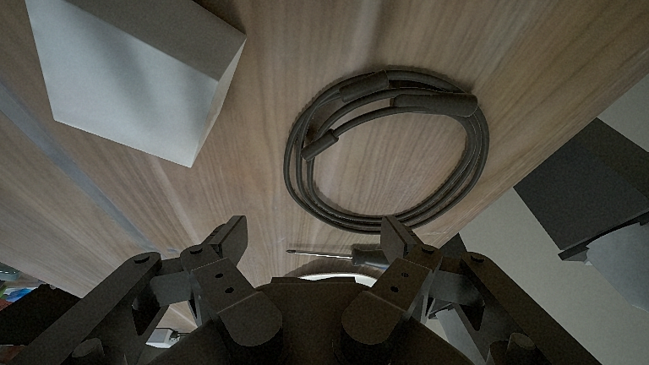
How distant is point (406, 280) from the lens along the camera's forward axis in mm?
74

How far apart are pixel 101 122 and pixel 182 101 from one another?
0.156 feet

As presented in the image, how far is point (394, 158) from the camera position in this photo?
0.747 ft

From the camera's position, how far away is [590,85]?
0.175 m

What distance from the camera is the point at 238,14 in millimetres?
137

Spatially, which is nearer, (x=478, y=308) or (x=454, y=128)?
(x=478, y=308)

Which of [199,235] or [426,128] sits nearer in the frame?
[426,128]

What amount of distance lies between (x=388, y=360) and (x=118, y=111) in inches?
5.96

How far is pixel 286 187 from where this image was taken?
24.9cm

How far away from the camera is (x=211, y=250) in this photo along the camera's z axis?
98mm

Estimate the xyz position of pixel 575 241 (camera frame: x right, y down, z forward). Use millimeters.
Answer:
(428, 100, 387)

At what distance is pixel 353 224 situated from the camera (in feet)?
1.012

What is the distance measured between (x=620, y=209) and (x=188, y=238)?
645 mm

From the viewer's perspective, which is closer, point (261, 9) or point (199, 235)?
point (261, 9)

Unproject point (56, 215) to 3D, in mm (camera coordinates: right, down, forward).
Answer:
(-342, 43, 289)

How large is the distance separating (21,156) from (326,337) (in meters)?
0.334

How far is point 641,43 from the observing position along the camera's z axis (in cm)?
15.4
